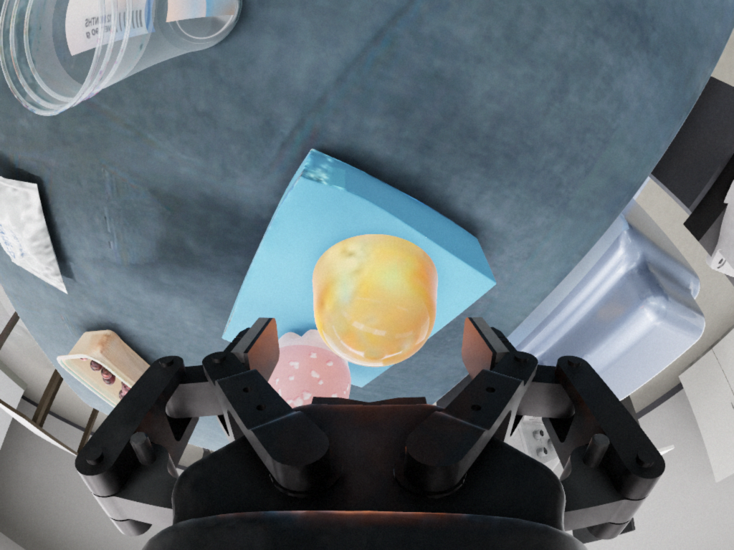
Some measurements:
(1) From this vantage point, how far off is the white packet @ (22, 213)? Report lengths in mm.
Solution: 189
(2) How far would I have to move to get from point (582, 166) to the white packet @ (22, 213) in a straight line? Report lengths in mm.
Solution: 477
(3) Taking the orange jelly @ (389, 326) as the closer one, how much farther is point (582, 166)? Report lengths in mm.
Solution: 34
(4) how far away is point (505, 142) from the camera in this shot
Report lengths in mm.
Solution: 185
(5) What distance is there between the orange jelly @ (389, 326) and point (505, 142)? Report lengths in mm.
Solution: 136
